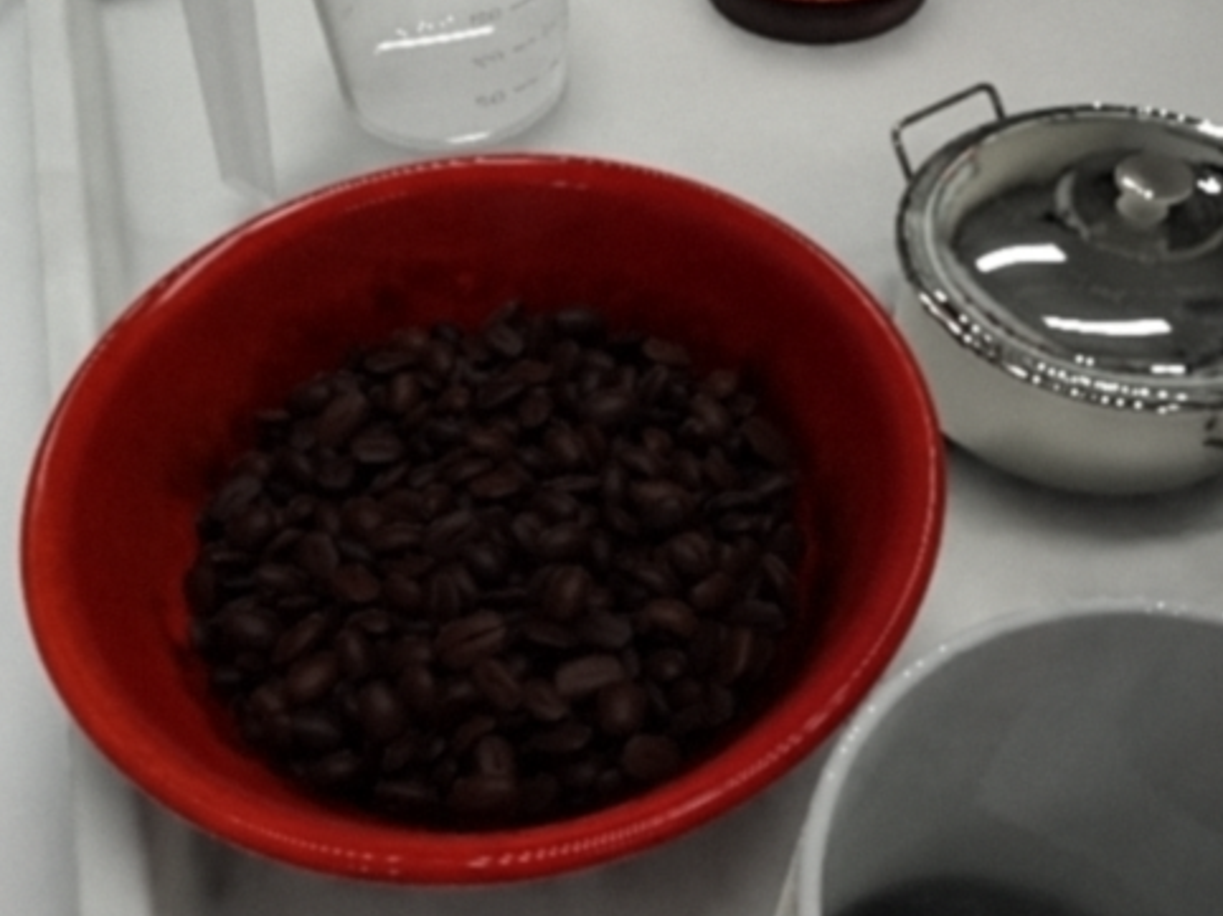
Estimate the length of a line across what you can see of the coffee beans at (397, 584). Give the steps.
True size: about 2.0 cm
Edges: (350, 629), (427, 558)
Size in the image = sqrt((427 - 350)^2 + (629 - 558)^2) = 105 px
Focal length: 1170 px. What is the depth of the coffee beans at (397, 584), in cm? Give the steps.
Distance from the camera = focal length * true size / size in the image = 1170 * 2.0 / 105 = 22.3 cm
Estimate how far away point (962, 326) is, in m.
0.242
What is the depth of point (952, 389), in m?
0.258
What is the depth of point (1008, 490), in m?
0.264
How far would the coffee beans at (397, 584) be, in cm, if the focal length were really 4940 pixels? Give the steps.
Distance from the camera = focal length * true size / size in the image = 4940 * 2.0 / 105 = 94.1 cm
